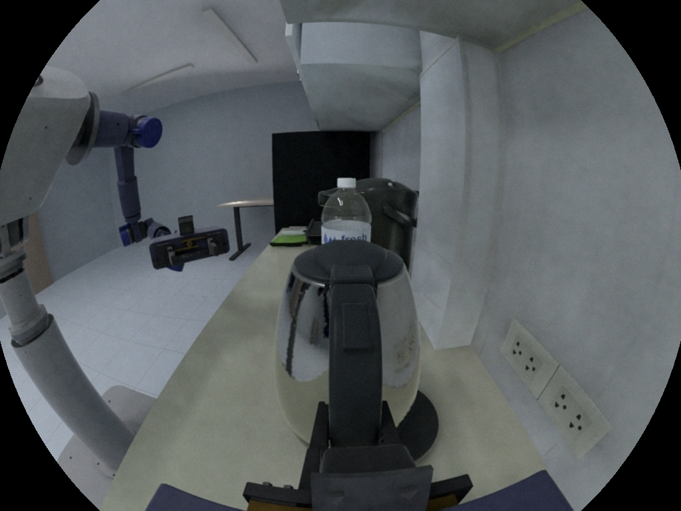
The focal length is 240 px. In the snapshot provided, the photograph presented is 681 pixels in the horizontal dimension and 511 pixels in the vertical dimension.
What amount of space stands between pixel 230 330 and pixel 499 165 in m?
0.627

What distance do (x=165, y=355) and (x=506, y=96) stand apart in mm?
1996

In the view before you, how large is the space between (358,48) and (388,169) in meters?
0.828

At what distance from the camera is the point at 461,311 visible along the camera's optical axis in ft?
1.344

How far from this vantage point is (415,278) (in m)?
0.580

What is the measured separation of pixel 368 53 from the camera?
0.404 metres

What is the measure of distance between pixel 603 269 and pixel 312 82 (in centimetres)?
70.7

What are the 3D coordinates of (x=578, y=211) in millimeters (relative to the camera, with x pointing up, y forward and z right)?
(51, 183, 281)

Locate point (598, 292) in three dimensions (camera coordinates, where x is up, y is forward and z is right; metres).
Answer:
(-0.040, 0.153, 0.283)

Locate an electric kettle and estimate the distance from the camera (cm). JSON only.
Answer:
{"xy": [352, 332], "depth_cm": 10.8}

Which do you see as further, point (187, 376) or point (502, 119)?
point (187, 376)

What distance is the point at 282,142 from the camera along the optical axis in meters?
1.271

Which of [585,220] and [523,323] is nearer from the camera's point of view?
[585,220]

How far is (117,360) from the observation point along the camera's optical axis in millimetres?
1066

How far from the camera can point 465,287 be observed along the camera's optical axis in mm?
392

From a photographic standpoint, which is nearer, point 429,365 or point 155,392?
point 429,365

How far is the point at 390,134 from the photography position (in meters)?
1.106

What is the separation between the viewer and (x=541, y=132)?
8.80 inches
